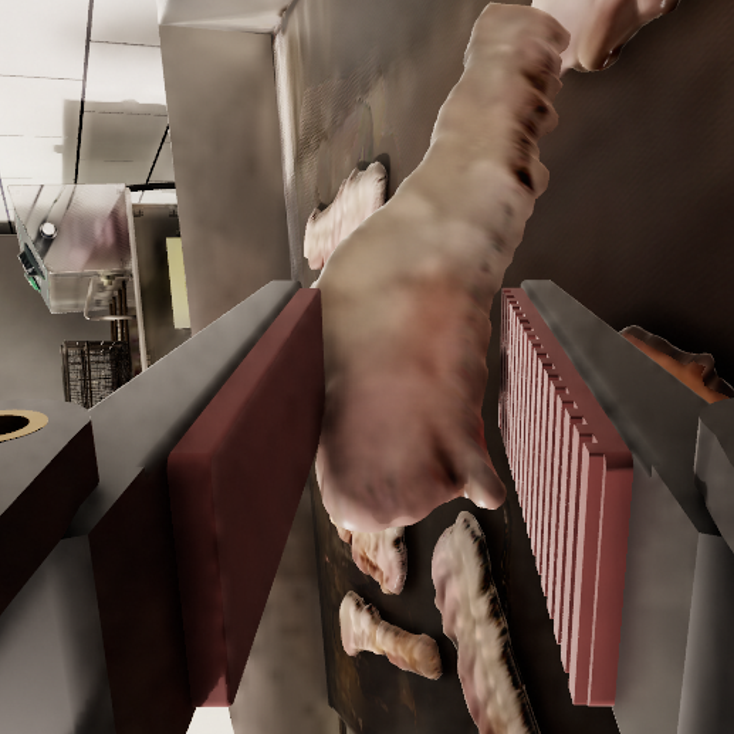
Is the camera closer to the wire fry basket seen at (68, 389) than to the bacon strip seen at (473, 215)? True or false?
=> False
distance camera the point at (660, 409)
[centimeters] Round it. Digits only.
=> 6
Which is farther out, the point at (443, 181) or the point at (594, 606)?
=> point at (443, 181)
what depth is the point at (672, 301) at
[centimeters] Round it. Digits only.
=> 24
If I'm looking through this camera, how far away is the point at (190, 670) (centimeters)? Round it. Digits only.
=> 6
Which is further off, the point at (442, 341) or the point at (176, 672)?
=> point at (442, 341)
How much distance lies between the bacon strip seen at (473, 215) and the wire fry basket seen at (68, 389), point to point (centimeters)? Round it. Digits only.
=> 89
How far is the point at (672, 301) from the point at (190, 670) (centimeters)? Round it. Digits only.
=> 21
